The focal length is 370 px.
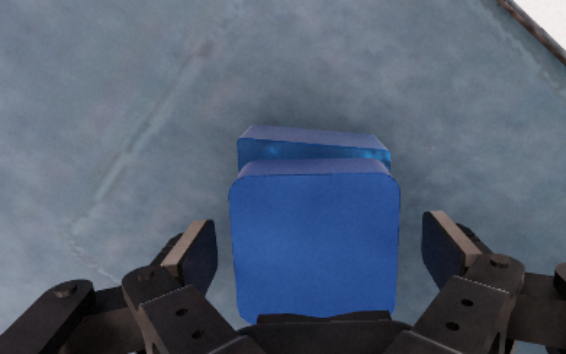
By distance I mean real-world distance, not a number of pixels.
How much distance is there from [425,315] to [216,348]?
4.1 centimetres

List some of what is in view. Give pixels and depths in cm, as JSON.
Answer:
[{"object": "blue block", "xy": [283, 228], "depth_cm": 13.7}]

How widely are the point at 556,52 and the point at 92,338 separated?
0.211 m

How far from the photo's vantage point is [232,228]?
13.8cm

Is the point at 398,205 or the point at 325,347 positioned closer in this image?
the point at 325,347

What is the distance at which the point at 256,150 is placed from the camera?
151 mm

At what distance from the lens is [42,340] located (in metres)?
0.085

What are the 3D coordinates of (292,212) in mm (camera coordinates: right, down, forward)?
(4, 13, 135)

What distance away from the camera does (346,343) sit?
77 millimetres

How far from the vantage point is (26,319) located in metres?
0.092

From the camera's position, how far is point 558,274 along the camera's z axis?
9.2cm

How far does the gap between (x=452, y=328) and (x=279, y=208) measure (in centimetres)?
7.4

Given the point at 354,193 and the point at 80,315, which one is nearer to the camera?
the point at 80,315

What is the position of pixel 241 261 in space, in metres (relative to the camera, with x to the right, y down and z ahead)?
(-0.015, 0.032, 0.142)

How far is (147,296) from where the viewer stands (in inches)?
3.82

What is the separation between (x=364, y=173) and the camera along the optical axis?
0.129m

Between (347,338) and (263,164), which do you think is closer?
(347,338)

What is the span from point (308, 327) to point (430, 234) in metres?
0.073
